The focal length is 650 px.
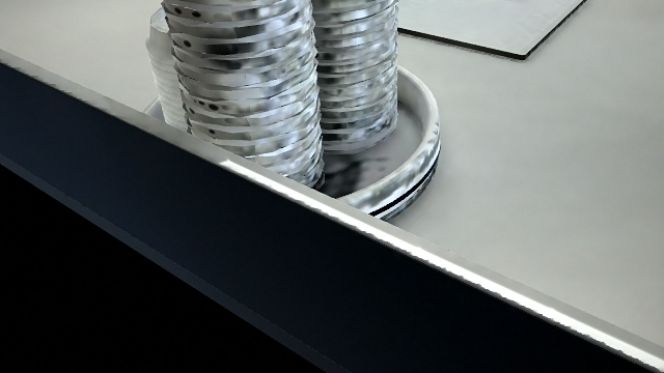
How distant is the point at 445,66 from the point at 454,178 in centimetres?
17.8

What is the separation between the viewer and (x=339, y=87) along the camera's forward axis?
446 mm

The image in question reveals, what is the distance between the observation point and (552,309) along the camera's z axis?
0.234 m

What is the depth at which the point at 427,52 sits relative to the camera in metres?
0.636

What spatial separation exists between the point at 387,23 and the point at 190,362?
0.299m

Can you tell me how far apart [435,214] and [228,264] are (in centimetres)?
14.8

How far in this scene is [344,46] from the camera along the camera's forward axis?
0.429 metres

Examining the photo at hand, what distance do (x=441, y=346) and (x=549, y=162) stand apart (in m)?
0.245

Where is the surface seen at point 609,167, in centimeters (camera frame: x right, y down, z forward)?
(20.1, -1.4, 46.7)

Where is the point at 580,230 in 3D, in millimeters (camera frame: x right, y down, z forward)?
(160, 28, 415)

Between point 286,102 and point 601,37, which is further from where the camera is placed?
point 601,37

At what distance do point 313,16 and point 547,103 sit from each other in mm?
234

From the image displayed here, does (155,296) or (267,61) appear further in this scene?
(155,296)

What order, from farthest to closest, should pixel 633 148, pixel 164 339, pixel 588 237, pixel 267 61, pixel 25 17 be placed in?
pixel 25 17, pixel 164 339, pixel 633 148, pixel 588 237, pixel 267 61

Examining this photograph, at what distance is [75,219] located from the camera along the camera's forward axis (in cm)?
52.7

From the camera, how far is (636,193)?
1.449 feet

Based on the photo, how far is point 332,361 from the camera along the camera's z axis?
0.350 metres

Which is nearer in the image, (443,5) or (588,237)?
(588,237)

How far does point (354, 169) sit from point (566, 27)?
1.095 ft

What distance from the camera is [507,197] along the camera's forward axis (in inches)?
17.60

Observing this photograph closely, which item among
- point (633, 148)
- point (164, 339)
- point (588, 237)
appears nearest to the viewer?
point (588, 237)

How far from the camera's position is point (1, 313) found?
0.933m

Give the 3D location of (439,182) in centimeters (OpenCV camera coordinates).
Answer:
(7.7, -0.3, 46.5)
